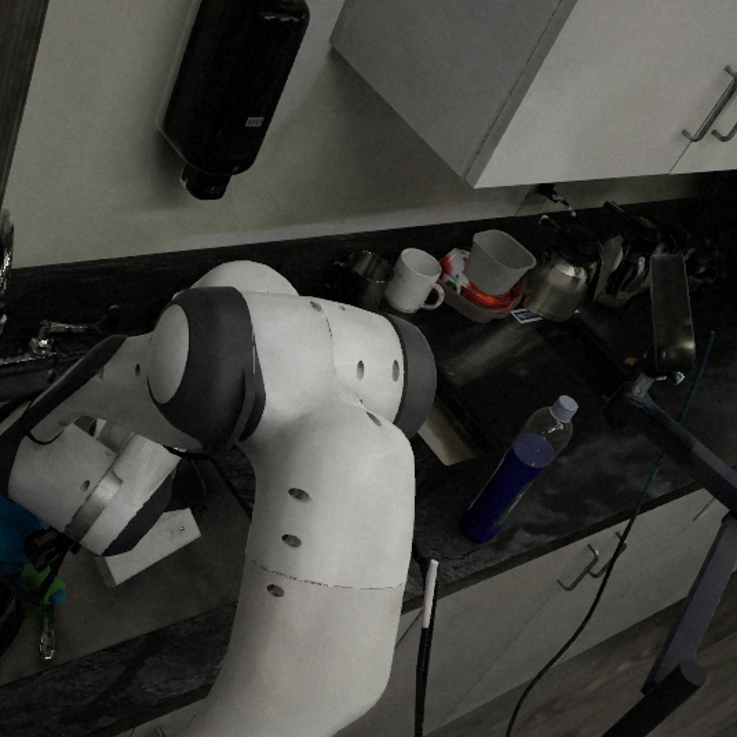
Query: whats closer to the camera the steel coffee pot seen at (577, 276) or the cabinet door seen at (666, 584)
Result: steel coffee pot
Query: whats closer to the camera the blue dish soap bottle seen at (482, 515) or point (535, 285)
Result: blue dish soap bottle seen at (482, 515)
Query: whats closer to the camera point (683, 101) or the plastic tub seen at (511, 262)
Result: point (683, 101)
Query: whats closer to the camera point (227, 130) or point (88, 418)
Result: point (227, 130)
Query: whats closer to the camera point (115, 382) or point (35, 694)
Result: point (115, 382)
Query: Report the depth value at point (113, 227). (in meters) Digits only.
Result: 1.50
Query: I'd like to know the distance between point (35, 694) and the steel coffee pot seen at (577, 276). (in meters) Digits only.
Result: 1.30
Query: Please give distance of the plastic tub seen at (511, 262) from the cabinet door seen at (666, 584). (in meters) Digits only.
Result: 0.99
